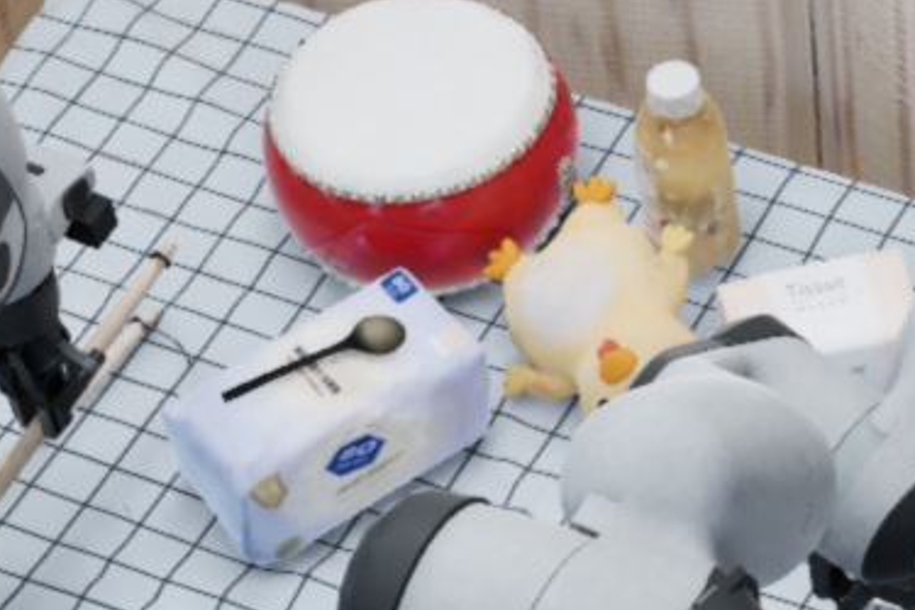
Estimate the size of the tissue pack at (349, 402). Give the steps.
Physical span: about 22.2 cm
Endpoints: (200, 496), (467, 330)
Apparent span = sqrt((467 - 200)^2 + (496 - 330)^2) = 314 px
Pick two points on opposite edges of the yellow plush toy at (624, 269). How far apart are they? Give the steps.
Physical span: about 14.9 cm
Endpoints: (517, 346), (685, 227)
Apparent span = sqrt((685 - 517)^2 + (346 - 227)^2) = 206 px
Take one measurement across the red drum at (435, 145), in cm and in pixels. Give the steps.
Physical span: about 23.6 cm
Endpoints: (261, 145), (578, 145)
Apparent span = 578 - 261 = 317 px
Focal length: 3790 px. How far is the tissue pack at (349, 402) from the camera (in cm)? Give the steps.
Depth = focal length * physical span / apparent span = 3790 * 22.2 / 314 = 268.0 cm
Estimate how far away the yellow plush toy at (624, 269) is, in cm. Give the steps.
Depth = focal length * physical span / apparent span = 3790 * 14.9 / 206 = 274.1 cm
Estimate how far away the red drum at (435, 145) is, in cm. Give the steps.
Depth = focal length * physical span / apparent span = 3790 * 23.6 / 317 = 282.2 cm
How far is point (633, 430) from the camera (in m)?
1.81
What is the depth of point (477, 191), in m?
2.78
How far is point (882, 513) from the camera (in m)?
2.10
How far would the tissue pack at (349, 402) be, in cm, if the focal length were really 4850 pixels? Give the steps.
Depth = focal length * physical span / apparent span = 4850 * 22.2 / 314 = 342.9 cm
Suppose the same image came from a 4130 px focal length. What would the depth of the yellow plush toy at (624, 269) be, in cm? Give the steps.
Depth = focal length * physical span / apparent span = 4130 * 14.9 / 206 = 298.7 cm
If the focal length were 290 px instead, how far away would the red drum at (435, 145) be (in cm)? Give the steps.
Depth = focal length * physical span / apparent span = 290 * 23.6 / 317 = 21.6 cm
